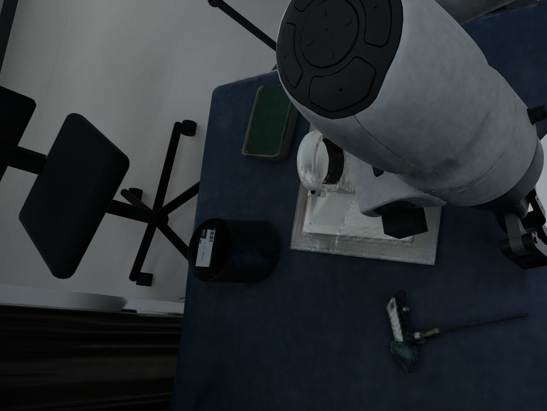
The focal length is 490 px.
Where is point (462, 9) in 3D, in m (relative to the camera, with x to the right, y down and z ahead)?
(0.104, -0.108, 0.273)

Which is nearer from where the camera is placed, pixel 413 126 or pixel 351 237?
pixel 413 126

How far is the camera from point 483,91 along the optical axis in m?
0.252

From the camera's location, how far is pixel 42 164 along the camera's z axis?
1689mm

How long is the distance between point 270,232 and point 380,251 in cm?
16.0

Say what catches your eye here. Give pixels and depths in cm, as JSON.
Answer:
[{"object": "black cylinder", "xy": [243, 252], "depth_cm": 62.0}]

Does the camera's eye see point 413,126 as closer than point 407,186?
Yes

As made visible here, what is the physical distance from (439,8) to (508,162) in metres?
0.117

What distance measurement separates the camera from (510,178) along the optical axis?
31.6cm

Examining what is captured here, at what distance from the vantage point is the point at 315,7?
0.232 m

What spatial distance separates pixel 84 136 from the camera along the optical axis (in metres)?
1.571

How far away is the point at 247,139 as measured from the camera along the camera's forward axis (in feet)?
2.396

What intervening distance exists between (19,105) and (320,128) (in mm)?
1603

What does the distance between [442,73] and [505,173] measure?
0.378 feet

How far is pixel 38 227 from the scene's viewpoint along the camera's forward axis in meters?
1.621

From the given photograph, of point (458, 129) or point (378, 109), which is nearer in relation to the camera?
point (378, 109)

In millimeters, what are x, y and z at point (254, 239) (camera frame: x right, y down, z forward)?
(-25, 43, 638)

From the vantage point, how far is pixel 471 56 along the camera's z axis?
0.792 ft
